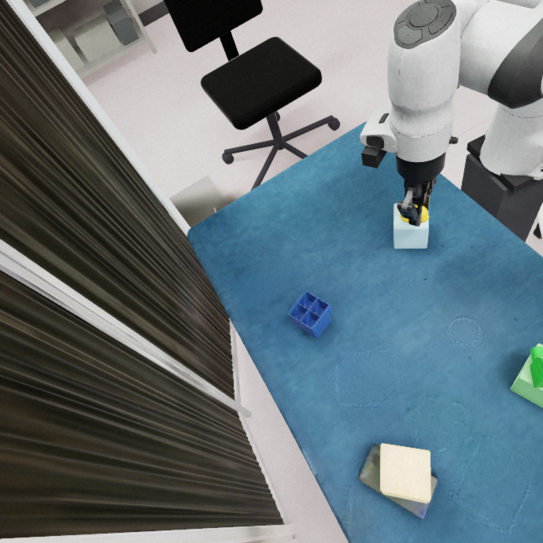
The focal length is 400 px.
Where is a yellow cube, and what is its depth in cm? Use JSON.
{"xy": [404, 483], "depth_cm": 55.9}
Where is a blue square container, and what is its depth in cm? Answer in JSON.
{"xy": [312, 320], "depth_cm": 81.3}
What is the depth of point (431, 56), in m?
0.450
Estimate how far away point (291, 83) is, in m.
1.669
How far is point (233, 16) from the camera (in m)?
1.752
